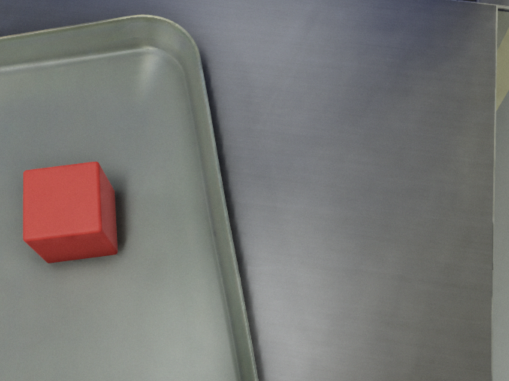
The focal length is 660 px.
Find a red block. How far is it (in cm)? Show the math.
Position in the image: (65, 195)
Opposite edges: (62, 165), (74, 259)
Apparent size = sqrt((74 - 62)^2 + (259 - 165)^2) = 95 px
Actual size ≈ 4.9 cm
Distance from the camera = focal length * actual size / apparent size = 660 * 4.9 / 95 = 34.0 cm
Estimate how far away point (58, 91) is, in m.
0.38
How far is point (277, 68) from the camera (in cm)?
38.7
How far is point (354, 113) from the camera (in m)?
0.38
